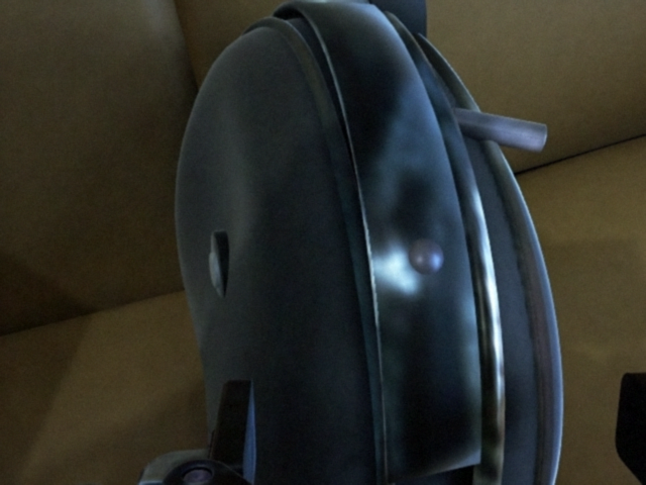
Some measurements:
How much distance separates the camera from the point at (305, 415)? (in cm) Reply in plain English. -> From where the picture was taken, the point at (305, 415) is about 16.0 cm away.
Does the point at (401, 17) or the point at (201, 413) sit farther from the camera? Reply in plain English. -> Checking the point at (401, 17) against the point at (201, 413), the farther from the camera turns out to be the point at (201, 413).
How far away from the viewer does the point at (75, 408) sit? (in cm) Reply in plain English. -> The z-distance from the camera to the point at (75, 408) is 34.8 cm.
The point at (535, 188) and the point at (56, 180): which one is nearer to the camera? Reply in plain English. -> Measured from the camera, the closer of the point at (535, 188) and the point at (56, 180) is the point at (56, 180).
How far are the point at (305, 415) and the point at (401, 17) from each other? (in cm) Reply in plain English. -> Measured point to point, the point at (305, 415) and the point at (401, 17) are 12.7 cm apart.
